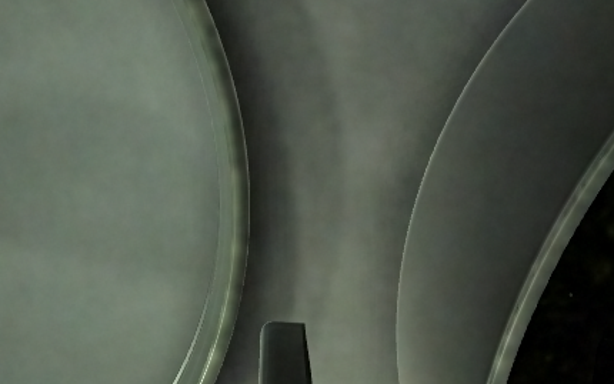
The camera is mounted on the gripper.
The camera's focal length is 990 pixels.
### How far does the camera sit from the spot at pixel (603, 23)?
16.0 centimetres

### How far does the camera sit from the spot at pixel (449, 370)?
16.3 centimetres

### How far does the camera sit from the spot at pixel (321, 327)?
25.1 centimetres

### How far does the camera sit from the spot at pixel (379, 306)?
25.0 centimetres

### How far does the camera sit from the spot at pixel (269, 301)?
24.9 centimetres

